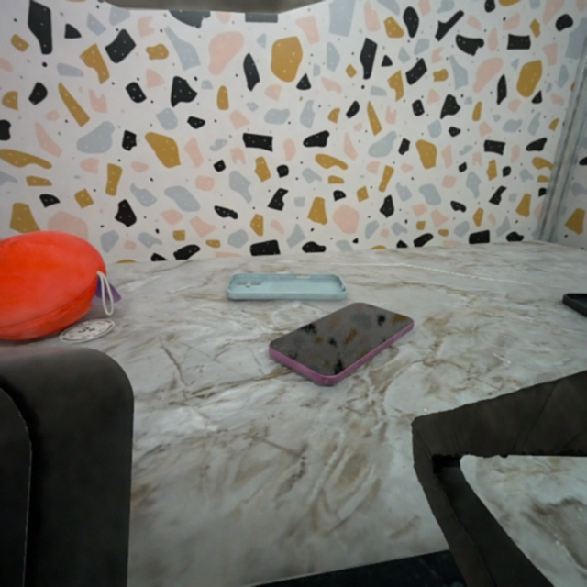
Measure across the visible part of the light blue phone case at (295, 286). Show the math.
True size ~ 15.7 cm
Endpoints: (226, 286), (345, 286)
Apparent size = 345 - 226 = 119 px
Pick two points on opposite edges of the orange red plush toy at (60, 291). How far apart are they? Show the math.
True size ~ 9.6 cm
Endpoints: (60, 232), (60, 329)
Apparent size = 329 - 232 = 97 px
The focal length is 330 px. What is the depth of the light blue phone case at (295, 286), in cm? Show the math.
Distance from the camera = focal length * true size / apparent size = 330 * 15.7 / 119 = 43.5 cm
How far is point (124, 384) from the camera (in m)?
0.023
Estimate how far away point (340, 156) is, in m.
0.624
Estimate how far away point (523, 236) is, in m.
0.789
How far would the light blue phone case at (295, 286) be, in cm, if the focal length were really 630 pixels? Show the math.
Distance from the camera = focal length * true size / apparent size = 630 * 15.7 / 119 = 83.1 cm
